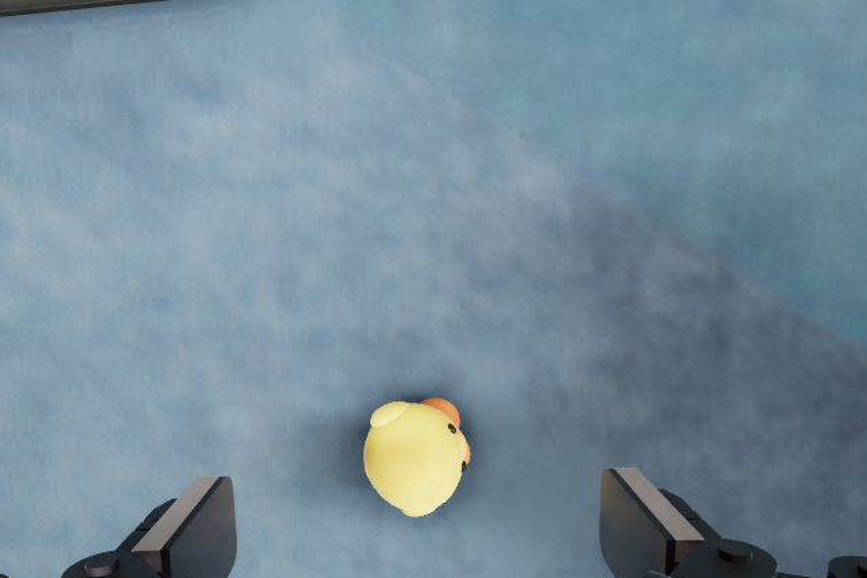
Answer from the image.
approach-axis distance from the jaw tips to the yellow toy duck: 2.6 centimeters
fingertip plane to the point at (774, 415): 5.1 centimeters
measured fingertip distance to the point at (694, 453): 10.3 centimeters
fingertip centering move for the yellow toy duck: left 0.3 centimeters and up 0.8 centimeters
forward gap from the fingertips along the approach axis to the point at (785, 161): 5.1 centimeters
